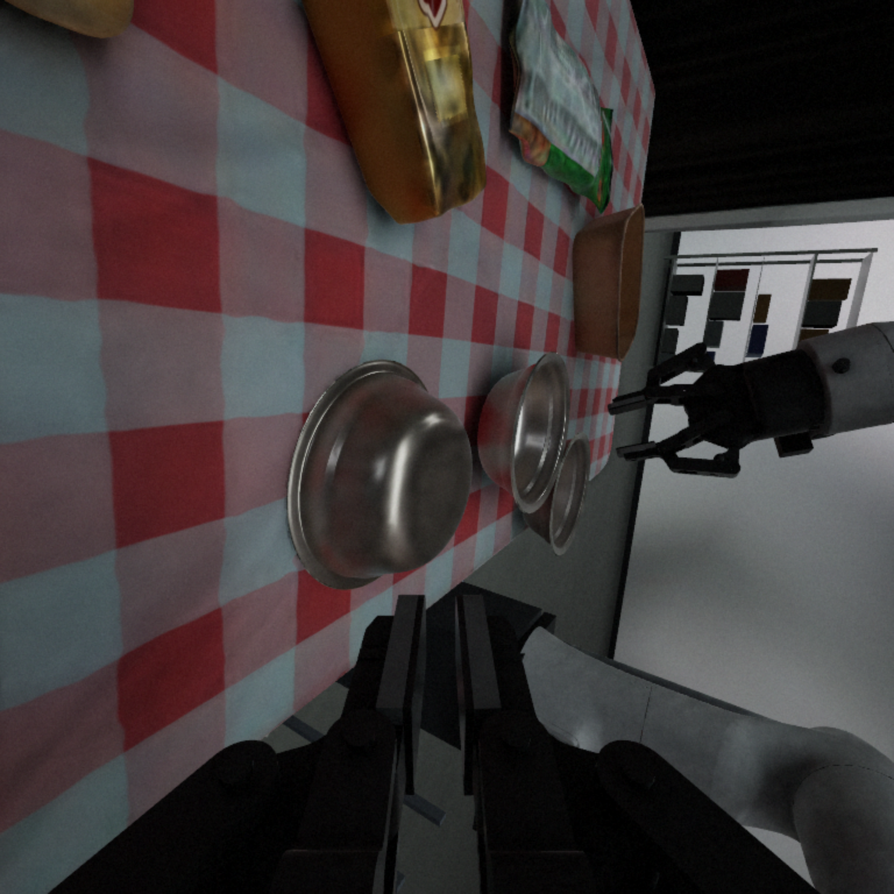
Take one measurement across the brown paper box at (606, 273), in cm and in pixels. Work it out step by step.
Real span ≈ 15.4 cm
Edge pixels: (602, 356), (610, 214)
Span in pixels = sqrt((610 - 602)^2 + (356 - 214)^2) = 142 px
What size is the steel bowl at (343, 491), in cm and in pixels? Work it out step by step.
Real span ≈ 10.7 cm
Edge pixels: (298, 555), (447, 406)
Span in pixels = sqrt((447 - 298)^2 + (555 - 406)^2) = 211 px
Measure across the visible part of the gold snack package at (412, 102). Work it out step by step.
Real span ≈ 6.3 cm
Edge pixels: (342, 114), (473, 92)
Span in pixels = sqrt((473 - 342)^2 + (114 - 92)^2) = 133 px
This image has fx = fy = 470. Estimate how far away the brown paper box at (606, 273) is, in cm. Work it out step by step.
Depth = focal length * real span / span in pixels = 470 * 15.4 / 142 = 51.0 cm
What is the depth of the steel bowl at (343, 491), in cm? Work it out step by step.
Depth = focal length * real span / span in pixels = 470 * 10.7 / 211 = 23.8 cm
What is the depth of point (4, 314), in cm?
12.4
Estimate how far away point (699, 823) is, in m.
0.066
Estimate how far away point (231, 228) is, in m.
0.174
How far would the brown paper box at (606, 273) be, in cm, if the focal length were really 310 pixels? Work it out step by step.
Depth = focal length * real span / span in pixels = 310 * 15.4 / 142 = 33.6 cm
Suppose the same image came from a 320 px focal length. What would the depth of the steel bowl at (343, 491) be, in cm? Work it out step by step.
Depth = focal length * real span / span in pixels = 320 * 10.7 / 211 = 16.2 cm
